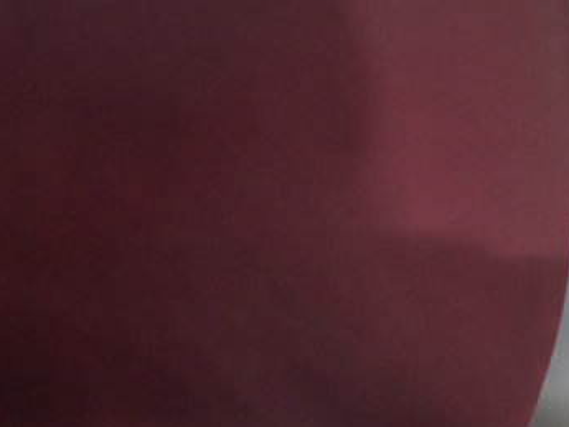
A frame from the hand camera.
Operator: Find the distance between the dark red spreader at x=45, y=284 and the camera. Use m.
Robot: Around 0.055 metres
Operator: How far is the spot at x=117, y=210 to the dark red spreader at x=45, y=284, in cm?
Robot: Around 1.4 centimetres
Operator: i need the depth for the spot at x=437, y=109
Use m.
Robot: Around 0.068 metres
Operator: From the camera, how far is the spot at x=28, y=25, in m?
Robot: Around 0.066 metres
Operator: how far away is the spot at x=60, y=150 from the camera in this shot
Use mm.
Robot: Around 62 millimetres
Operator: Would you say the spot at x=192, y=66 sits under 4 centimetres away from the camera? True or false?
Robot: False
